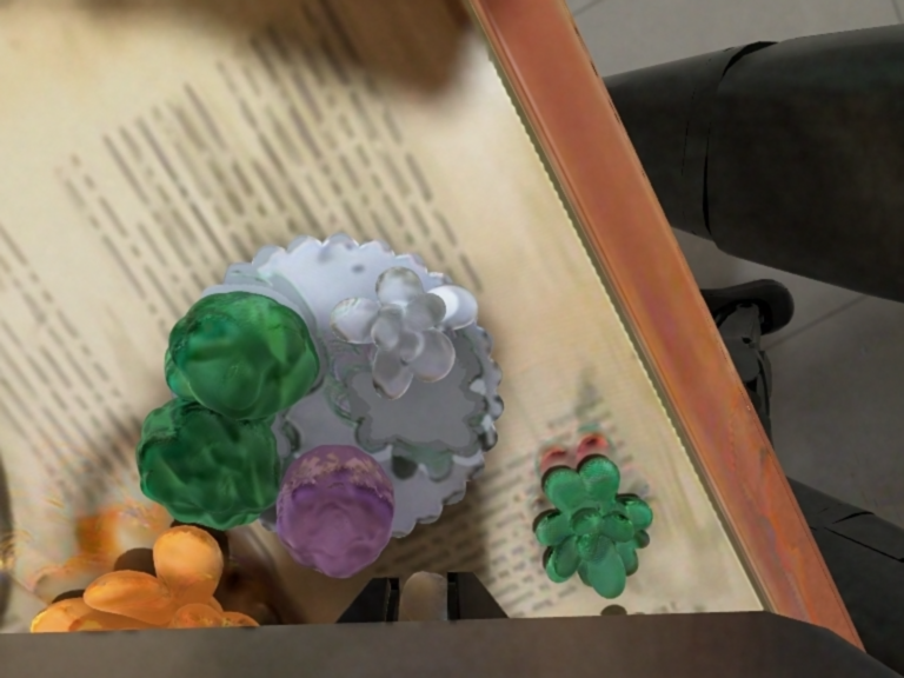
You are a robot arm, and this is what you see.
To grab the green succulent at x=602, y=537, do I steer left or right?

Right.

How much should the claw move across and up or down to aim at the small white succulent at x=399, y=338? Write numbers in words.

One centimetre to the left / three centimetres up.

How far does the hand have to reach forward to get level with the small white succulent at x=399, y=338? Write numbers in words.

Three centimetres.

Tell me the gap between the fingertips and the purple flower at x=317, y=514. Write numbers in words.

Three centimetres.

What's the along-axis gap between the gripper tips and the green succulent at x=602, y=537? Write numbers in words.

Four centimetres.

